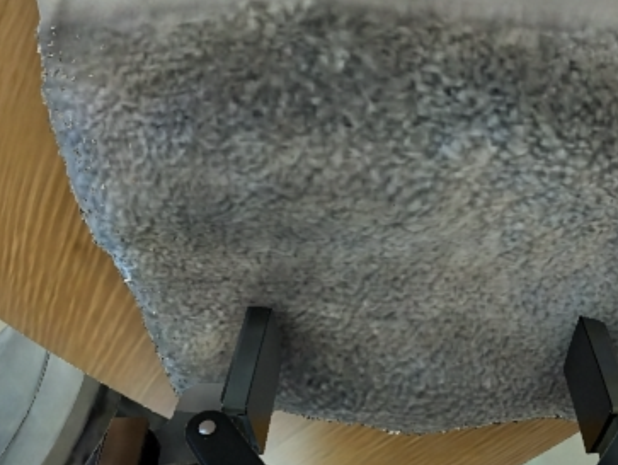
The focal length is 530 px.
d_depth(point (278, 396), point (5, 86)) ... 2.5 cm
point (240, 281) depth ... 14.2 cm
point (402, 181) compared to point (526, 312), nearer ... Point (402, 181)
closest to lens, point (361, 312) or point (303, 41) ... Point (303, 41)
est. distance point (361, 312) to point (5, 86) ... 12.4 cm
